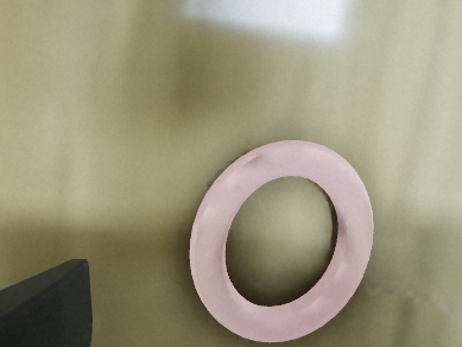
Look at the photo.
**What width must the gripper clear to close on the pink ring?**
The physical width of the pink ring comes out to 0.044 meters.

